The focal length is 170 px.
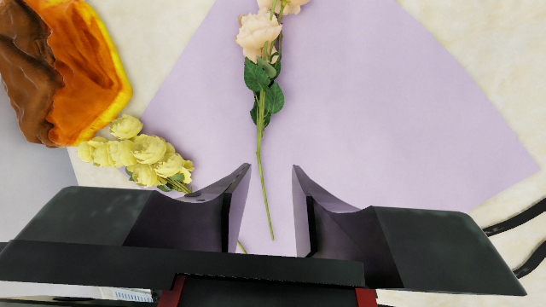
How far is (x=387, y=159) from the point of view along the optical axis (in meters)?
0.280

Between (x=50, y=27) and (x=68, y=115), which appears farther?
(x=68, y=115)

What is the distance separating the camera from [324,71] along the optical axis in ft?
0.870

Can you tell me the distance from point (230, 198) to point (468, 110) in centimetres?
35.9

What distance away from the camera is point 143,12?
29.1 centimetres

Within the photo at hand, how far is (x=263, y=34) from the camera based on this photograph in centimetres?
21.7

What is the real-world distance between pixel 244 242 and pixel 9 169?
51.3 centimetres

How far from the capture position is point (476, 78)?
24.0 cm

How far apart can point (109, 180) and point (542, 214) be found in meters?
0.817

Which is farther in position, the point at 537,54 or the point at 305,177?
the point at 537,54

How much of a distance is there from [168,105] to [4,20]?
0.268 metres

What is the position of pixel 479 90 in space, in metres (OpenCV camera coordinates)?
(0.292, -0.089, 0.240)

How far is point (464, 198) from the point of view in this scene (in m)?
0.277

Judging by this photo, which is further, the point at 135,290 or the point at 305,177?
the point at 135,290

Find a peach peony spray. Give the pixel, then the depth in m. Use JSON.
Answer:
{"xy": [251, 39], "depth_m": 0.223}

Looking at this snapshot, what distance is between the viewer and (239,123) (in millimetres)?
308

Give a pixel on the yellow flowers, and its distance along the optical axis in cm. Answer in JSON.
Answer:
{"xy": [142, 157], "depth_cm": 29.4}

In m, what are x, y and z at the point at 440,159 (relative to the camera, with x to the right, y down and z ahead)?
(0.267, 0.009, 0.269)

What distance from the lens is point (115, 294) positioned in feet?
1.660
